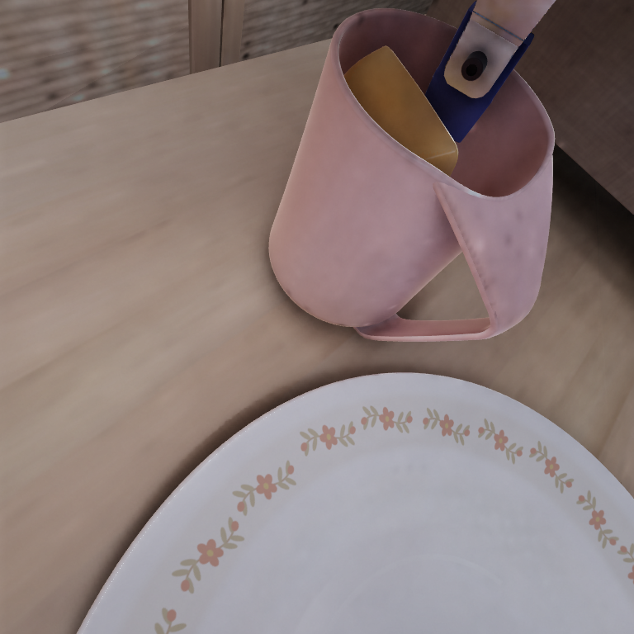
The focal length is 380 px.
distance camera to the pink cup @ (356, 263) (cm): 14.0
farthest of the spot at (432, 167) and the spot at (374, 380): spot at (374, 380)
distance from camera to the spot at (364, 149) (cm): 10.5
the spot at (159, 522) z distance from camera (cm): 11.8
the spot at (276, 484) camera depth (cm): 13.7
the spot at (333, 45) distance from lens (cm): 10.9
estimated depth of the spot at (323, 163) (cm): 12.1
